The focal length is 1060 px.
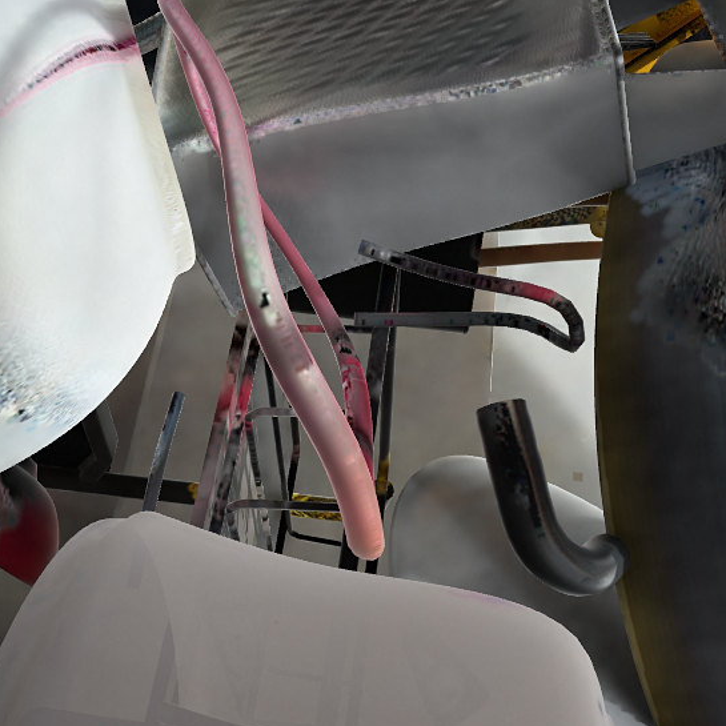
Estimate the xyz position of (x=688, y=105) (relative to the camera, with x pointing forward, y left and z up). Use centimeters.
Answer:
(26.2, -8.1, 6.4)

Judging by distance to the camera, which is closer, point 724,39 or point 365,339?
point 724,39

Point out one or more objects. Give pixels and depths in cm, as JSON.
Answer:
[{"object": "metal box grater", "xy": [486, 79], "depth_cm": 25.4}]

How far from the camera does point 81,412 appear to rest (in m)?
0.24

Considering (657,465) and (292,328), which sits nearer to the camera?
(292,328)

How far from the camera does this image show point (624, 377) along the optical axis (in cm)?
25.9

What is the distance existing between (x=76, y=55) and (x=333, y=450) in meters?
0.09

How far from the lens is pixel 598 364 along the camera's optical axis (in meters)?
0.26

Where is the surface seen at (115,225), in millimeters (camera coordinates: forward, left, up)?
(211, 49, 27)

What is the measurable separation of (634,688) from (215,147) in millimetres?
175

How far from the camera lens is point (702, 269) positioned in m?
0.26

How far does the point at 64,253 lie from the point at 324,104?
85 millimetres

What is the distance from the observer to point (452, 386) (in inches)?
24.22

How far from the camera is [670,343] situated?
255mm

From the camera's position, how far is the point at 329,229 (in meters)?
0.28

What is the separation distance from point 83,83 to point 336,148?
0.08 m

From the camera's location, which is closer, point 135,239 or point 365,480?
point 365,480

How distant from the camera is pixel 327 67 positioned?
27.0cm
